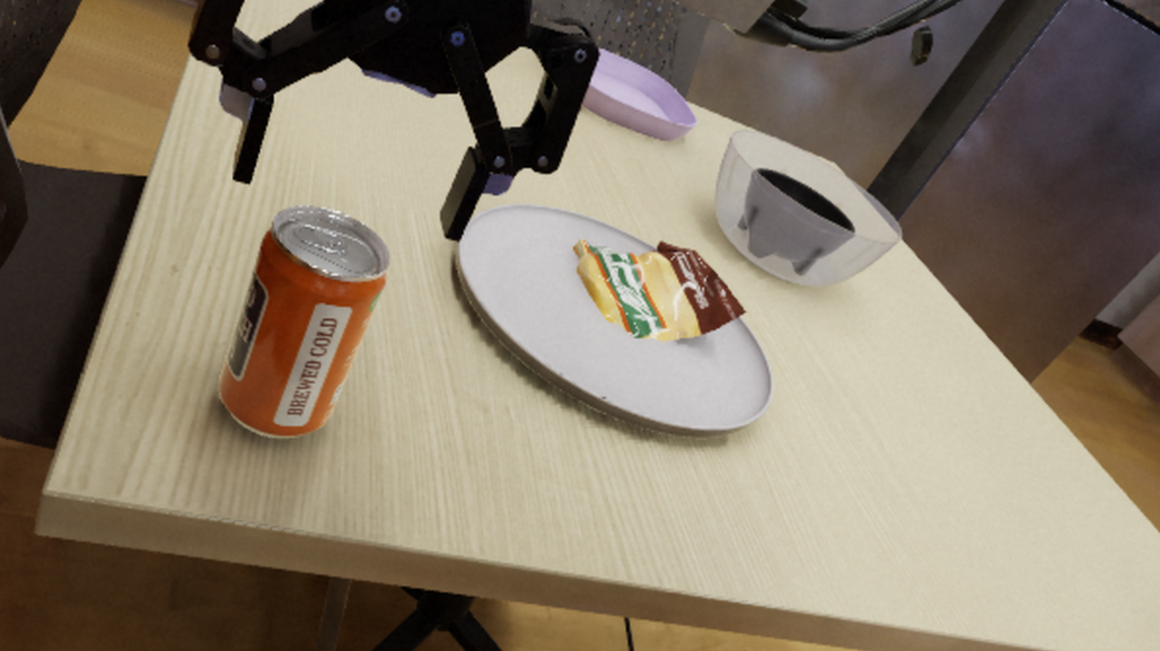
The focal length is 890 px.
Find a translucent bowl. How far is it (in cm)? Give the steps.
Pixel: (738, 204)
Opposite edges: (717, 177), (878, 257)
Span in the image = sqrt((878 - 717)^2 + (257 - 177)^2) = 180 px
Actual span: about 17.4 cm
Distance from the camera = focal length * actual span / span in the image = 890 * 17.4 / 180 = 86.0 cm
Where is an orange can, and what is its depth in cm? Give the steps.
Pixel: (268, 370)
Opposite edges: (268, 437), (338, 213)
Span in the image = sqrt((338 - 268)^2 + (437 - 213)^2) = 235 px
Actual span: about 11.3 cm
Distance from the camera = focal length * actual span / span in the image = 890 * 11.3 / 235 = 42.8 cm
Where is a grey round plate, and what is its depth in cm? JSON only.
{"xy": [640, 384], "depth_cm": 62.5}
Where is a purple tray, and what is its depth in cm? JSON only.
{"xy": [644, 100], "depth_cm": 117.8}
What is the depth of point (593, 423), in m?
0.571
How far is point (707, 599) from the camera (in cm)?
49.2
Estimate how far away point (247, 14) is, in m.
0.829
